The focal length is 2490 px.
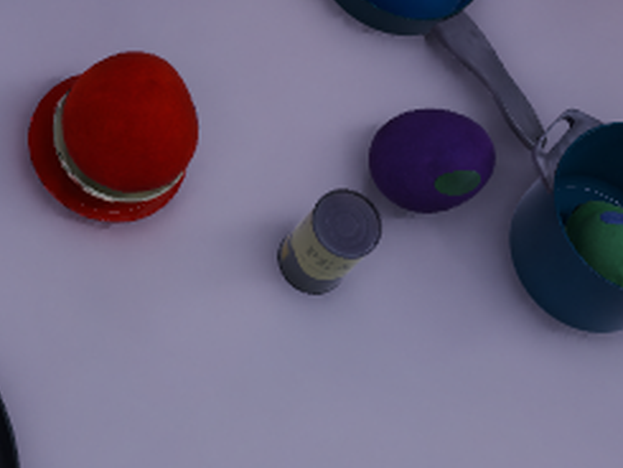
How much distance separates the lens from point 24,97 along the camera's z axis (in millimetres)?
1478

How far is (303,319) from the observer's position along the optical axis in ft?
4.878

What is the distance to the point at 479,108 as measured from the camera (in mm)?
1585

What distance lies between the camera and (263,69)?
1.541 meters

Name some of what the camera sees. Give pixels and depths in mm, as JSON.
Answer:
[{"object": "red plush toy", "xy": [138, 110], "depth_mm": 1389}, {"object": "purple toy vegetable", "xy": [448, 158], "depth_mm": 1494}]

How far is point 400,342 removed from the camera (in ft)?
4.932

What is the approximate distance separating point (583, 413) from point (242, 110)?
27.8 cm

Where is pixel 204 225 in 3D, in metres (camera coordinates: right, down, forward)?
(-0.064, -0.005, 1.488)

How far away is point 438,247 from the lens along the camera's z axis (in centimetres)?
153.6

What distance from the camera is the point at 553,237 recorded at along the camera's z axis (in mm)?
1486

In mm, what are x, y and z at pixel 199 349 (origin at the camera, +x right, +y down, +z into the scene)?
(-65, 67, 1456)

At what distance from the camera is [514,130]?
156.2cm
